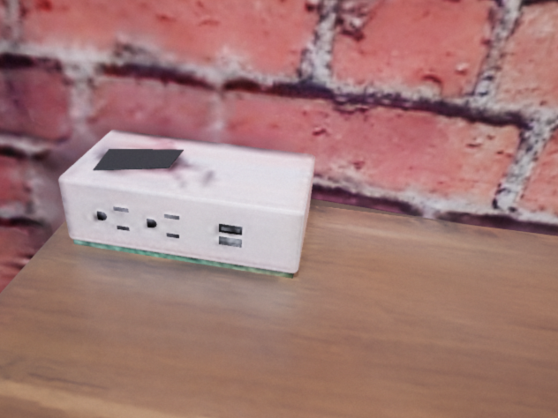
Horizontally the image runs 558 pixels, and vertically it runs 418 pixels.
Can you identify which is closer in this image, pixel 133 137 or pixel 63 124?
pixel 133 137

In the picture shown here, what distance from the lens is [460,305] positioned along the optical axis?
275 mm

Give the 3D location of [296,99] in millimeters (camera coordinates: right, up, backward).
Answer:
(11, 71, -317)

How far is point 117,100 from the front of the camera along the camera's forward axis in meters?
0.334

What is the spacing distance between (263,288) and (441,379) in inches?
3.97

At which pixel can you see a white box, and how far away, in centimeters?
[126,199], 26.8 centimeters

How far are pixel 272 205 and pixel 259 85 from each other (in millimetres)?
96

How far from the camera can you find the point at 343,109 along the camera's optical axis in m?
0.317

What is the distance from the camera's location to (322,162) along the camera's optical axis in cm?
33.9

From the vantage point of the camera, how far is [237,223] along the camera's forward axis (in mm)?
266

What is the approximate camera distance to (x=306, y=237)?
0.316 meters

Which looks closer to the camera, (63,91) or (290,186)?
(290,186)

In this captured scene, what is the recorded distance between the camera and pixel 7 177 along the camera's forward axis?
0.378 m

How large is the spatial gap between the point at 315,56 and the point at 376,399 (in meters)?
0.197

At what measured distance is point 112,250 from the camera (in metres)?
0.292

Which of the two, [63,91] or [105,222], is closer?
[105,222]

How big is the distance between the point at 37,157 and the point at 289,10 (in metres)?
0.219

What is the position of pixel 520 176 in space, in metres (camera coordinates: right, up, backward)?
(0.155, 0.021, -0.320)
